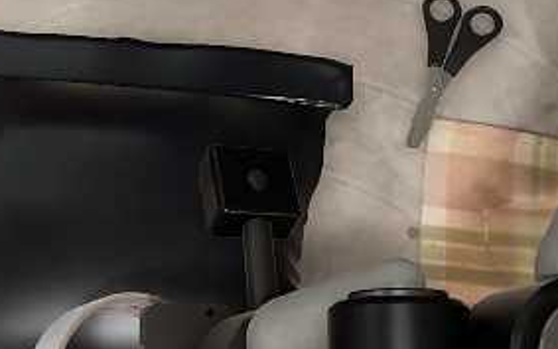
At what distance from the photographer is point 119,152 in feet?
2.83

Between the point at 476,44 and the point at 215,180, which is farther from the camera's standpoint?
the point at 476,44

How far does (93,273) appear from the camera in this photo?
828mm

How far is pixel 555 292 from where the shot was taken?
0.49 meters

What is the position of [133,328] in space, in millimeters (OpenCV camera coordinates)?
(-95, 100, 824)

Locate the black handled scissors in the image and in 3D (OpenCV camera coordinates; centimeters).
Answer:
(474,42), at (14.9, -10.0, 99.2)

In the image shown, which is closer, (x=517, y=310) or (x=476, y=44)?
(x=517, y=310)

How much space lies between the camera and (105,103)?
89.2 cm

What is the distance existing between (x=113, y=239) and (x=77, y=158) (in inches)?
2.51

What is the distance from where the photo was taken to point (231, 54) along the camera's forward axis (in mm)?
967

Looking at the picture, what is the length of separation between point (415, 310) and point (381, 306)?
1.3cm

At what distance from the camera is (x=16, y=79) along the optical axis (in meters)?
0.94

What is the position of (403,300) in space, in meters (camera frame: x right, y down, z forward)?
(0.048, 0.049, 0.498)

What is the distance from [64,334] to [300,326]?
156 mm

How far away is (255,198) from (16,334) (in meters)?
0.29

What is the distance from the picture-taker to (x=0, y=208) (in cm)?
84.1

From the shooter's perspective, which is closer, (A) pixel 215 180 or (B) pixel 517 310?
(B) pixel 517 310

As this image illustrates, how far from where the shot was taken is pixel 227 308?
60.1cm
